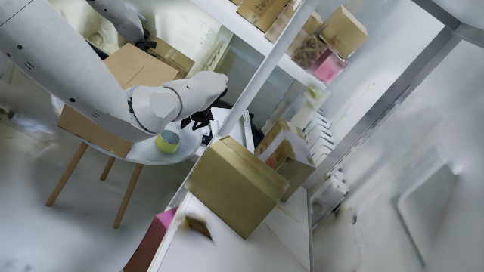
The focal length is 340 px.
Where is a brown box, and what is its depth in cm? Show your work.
Position in the image: (231, 199)
Edge pixels: (200, 158), (269, 213)
Size in pixels = √((269 - 200)² + (213 - 158)²) = 88 px
Physical size ≈ 19.5 cm
Distance from the camera = focal length · physical size / size in pixels = 340 · 19.5 / 88 = 75.3 cm
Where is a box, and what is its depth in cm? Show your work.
Position in the image: (333, 30)
Edge pixels: (328, 48), (356, 20)
Size in pixels = √((356 - 328)² + (48 - 20)²) = 40 px
Physical size ≈ 15.7 cm
Distance from the camera = focal length · physical size / size in pixels = 340 · 15.7 / 40 = 133.4 cm
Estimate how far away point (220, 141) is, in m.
0.79
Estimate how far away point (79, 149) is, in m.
1.37
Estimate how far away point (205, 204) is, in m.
0.81
